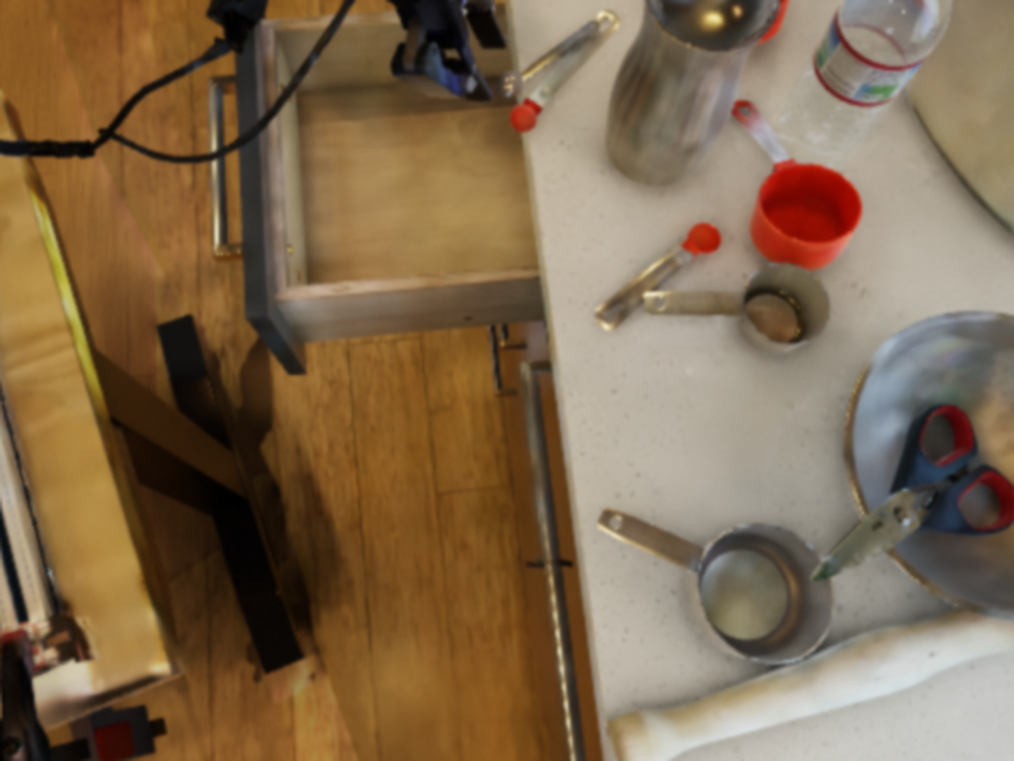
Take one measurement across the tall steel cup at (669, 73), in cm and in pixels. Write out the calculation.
True size ≈ 7.8 cm
Opposite edges: (624, 59), (737, 94)
Size in pixels = √((737 − 624)² + (94 − 59)²) = 118 px
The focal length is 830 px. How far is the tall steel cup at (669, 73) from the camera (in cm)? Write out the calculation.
Distance from the camera = focal length × true size / size in pixels = 830 × 7.8 / 118 = 54.9 cm
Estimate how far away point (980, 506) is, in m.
0.581
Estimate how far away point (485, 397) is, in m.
1.538
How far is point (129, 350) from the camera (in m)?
1.537
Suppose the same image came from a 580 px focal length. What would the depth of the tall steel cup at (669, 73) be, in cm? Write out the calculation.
Distance from the camera = focal length × true size / size in pixels = 580 × 7.8 / 118 = 38.3 cm
